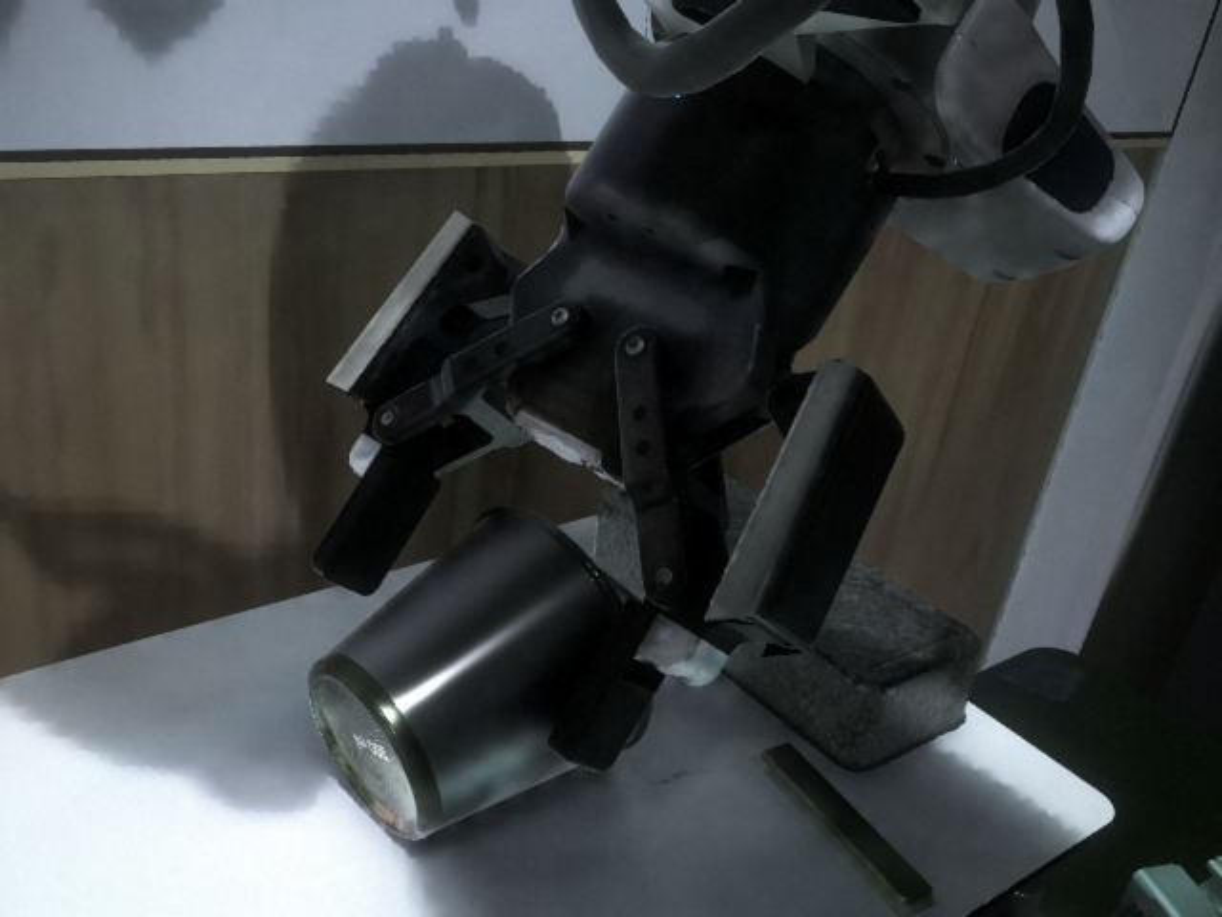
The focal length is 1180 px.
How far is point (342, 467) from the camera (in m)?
0.561
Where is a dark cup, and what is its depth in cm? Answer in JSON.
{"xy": [438, 686], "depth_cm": 26.3}
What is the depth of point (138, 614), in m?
0.541
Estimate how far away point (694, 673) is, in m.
0.256
